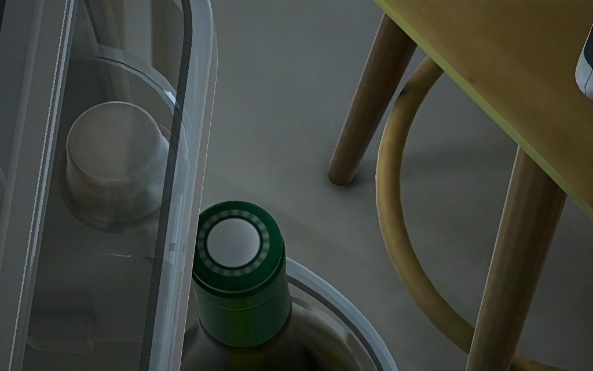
Which is closer to the camera if you compare pixel [581, 295] and the pale tapered cylinder near [117, 148]?
=> the pale tapered cylinder near [117, 148]
Check whether the distance from the camera to pixel [237, 297] exceeds 10 inches. (yes/no)
=> yes
whats closer to the camera pixel [471, 365] or pixel [357, 225]
=> pixel [471, 365]
Give the depth of pixel [88, 204] relative to the camera. Round it. Don't use digits.
=> twenty-one inches
camera to pixel [461, 43] distance pls
Round it. Don't use digits.
=> thirty-six inches
Pixel [88, 204] to pixel [357, 225], how far? Round it. Don't use digits.
=> thirty-nine inches
Is distance camera to pixel [449, 188] smaller than 30 inches? (yes/no)
=> no
What is the direct line distance between the pale tapered cylinder near [117, 148] and pixel [449, 188]? Round it. Don't use digits.
=> forty inches
